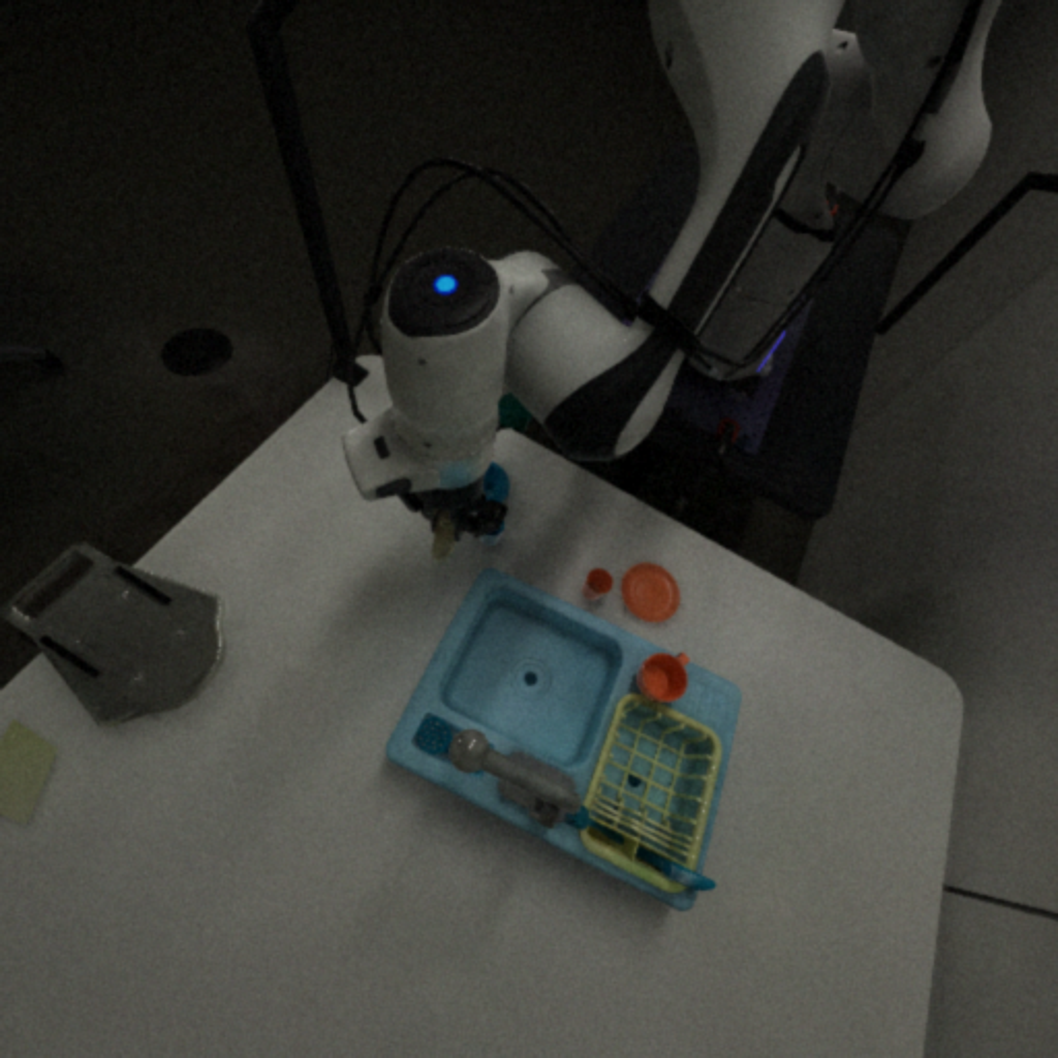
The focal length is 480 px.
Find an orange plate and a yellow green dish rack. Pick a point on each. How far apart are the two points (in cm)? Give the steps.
Orange plate: at (658, 589), depth ≈ 79.3 cm
Yellow green dish rack: at (656, 877), depth ≈ 53.4 cm
Offset in the image plane ≈ 29.3 cm
Depth offset = 79.3 - 53.4 = 25.9 cm
Total distance = sqrt(offset in the image plane^2 + depth offset^2) = sqrt(29.3^2 + 25.9^2) = 39.1 cm
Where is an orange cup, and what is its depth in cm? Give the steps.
Pixel: (656, 672)
Edge pixels: (663, 652), (663, 702)
Size in the image = 702 - 652 = 50 px
True size ≈ 6.2 cm
Depth = focal length * true size / size in the image = 480 * 6.2 / 50 = 59.5 cm
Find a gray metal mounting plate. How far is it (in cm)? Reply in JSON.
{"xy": [131, 614], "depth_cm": 65.1}
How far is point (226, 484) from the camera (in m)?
0.771
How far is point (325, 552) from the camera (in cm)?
74.6
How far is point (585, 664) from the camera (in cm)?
68.7
